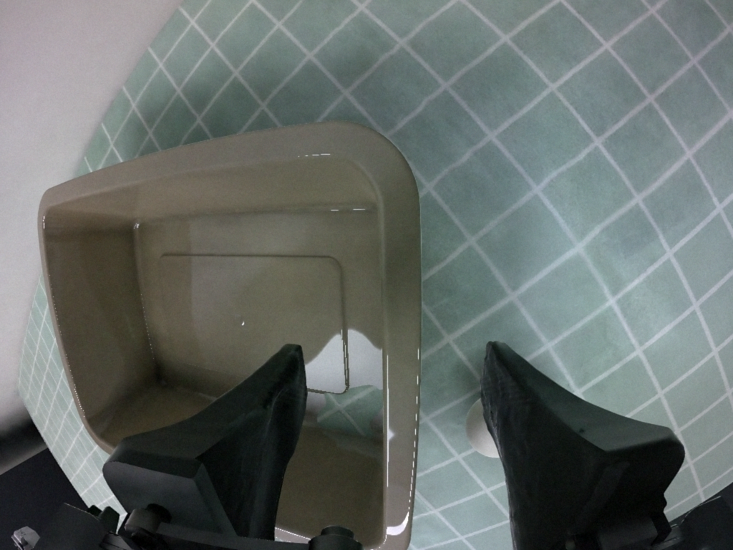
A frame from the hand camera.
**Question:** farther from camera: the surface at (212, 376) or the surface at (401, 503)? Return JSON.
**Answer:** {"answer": "surface at (212, 376)"}

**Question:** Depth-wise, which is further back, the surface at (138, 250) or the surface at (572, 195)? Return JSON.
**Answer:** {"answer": "surface at (138, 250)"}

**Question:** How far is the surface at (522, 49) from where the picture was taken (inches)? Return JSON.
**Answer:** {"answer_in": 6.9}

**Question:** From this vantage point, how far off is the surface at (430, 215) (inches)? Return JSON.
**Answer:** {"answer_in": 8.5}

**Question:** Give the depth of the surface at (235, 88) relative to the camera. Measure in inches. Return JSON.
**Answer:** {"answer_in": 9.4}

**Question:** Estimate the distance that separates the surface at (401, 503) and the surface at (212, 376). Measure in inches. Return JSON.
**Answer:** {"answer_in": 8.2}

